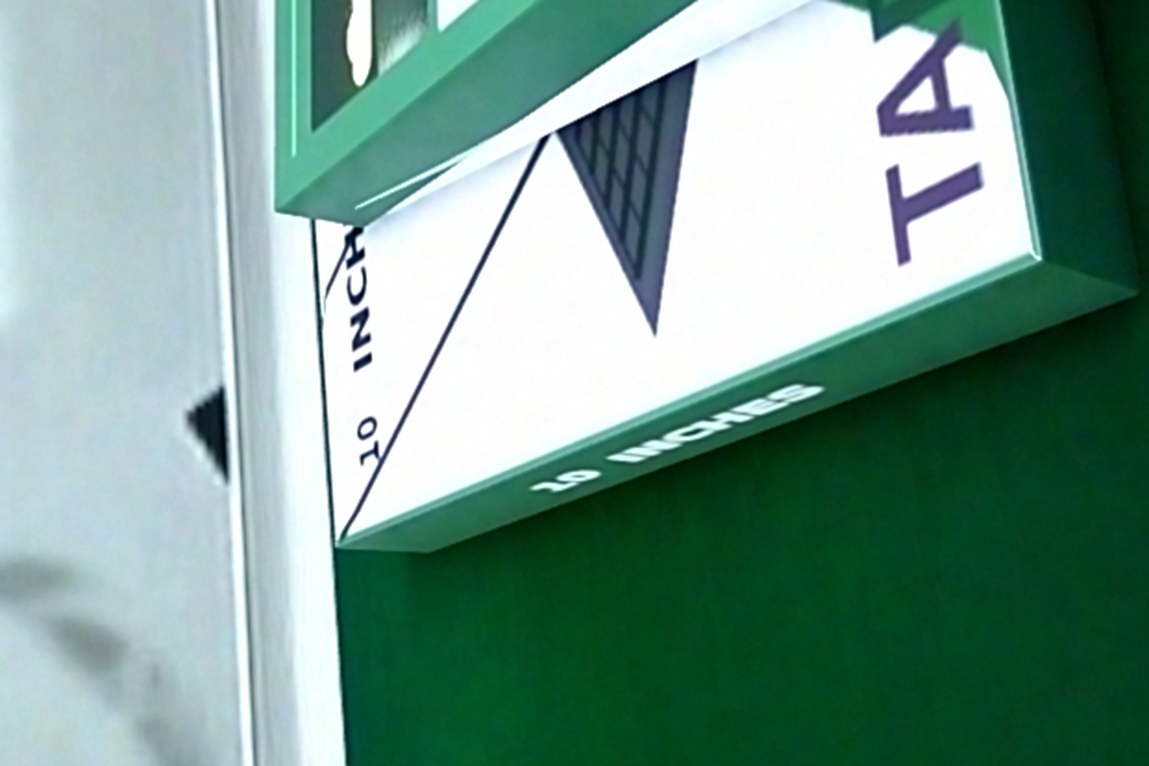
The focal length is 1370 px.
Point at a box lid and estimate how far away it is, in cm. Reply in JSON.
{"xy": [811, 161], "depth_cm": 30.4}
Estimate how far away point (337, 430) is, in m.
0.461
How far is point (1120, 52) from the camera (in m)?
0.289
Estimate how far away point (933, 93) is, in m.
0.280
